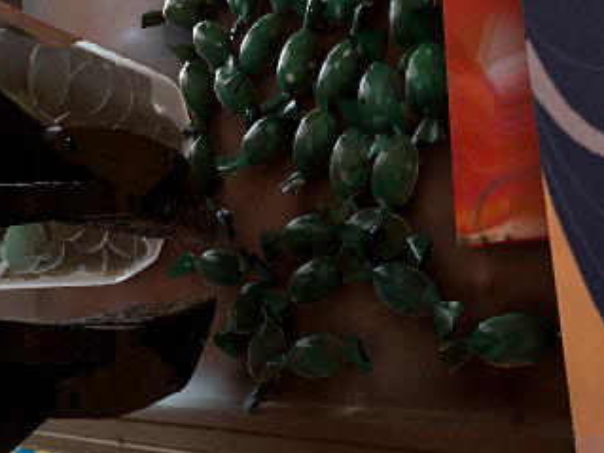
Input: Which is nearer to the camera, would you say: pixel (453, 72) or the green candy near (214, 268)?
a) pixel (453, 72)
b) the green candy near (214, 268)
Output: a) pixel (453, 72)
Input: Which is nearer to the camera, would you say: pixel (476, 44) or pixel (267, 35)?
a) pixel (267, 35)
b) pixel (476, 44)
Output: b) pixel (476, 44)
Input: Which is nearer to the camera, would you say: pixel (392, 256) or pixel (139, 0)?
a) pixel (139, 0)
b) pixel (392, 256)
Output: b) pixel (392, 256)
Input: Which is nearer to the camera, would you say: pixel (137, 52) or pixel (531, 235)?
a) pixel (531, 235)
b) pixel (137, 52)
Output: a) pixel (531, 235)
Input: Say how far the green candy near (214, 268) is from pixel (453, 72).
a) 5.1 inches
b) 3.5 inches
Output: a) 5.1 inches
